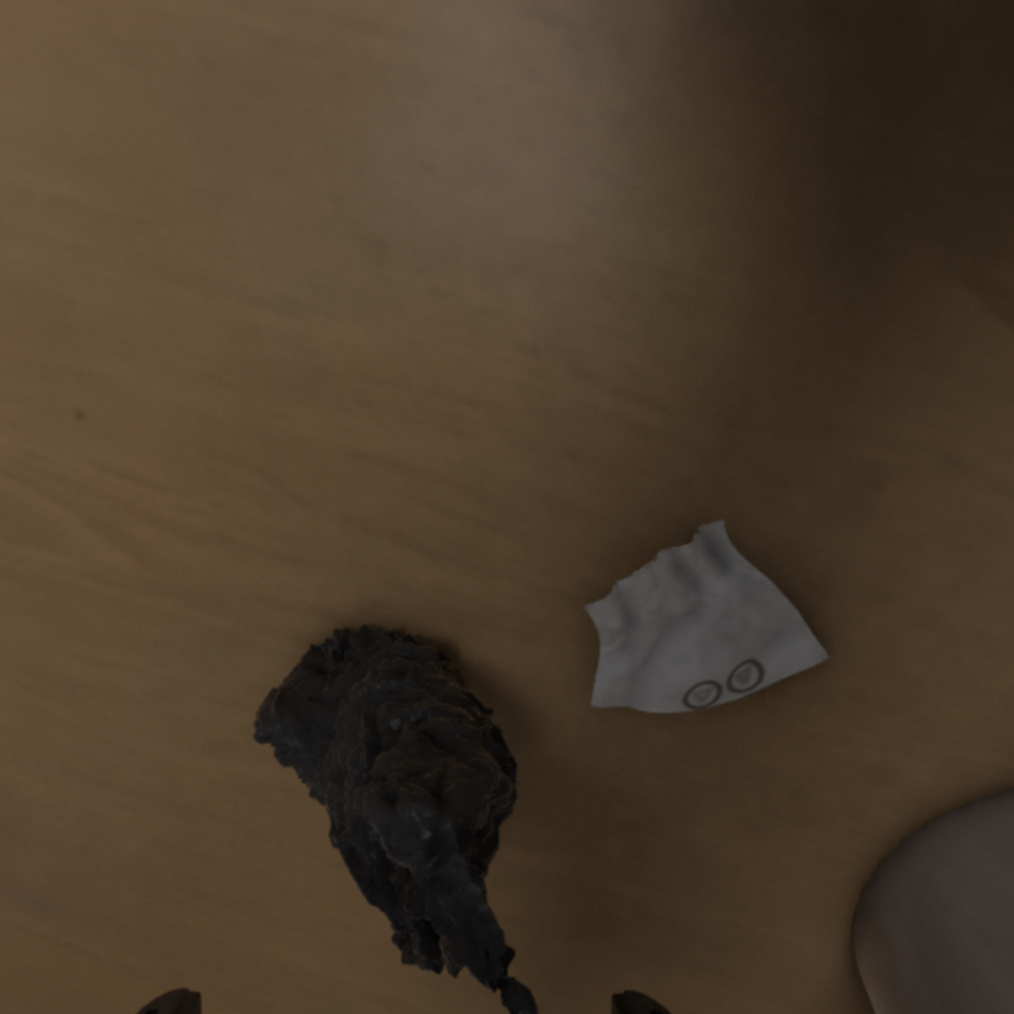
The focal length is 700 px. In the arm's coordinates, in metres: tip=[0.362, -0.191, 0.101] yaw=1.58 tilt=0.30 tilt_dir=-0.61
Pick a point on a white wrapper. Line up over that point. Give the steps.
White wrapper: at (689, 644)
Where the gripper would land: (435, 879)
Gap right in the image ≈ 0.088 m
Gap up in the image ≈ 0.011 m
Image right, in the arm's axes = (cos(yaw), sin(yaw)) = (cos(1.58), sin(1.58)) = (-0.009, 1.000)
Image up, in the arm's axes = (-sin(yaw), cos(yaw)) = (-1.000, -0.009)
Move = gap right × image right + gap up × image up = 0.088 × (-0.009, 1.000) + 0.011 × (-1.000, -0.009) = (-0.012, 0.088) m
New position = tip + move = (0.362, -0.191) + (-0.012, 0.088) = (0.350, -0.103) m
Length of the move = √((-0.012)² + 0.088²) = 0.089 m
Lined up already (within 0.02 m)? 0.089 ≥ 0.02, so no
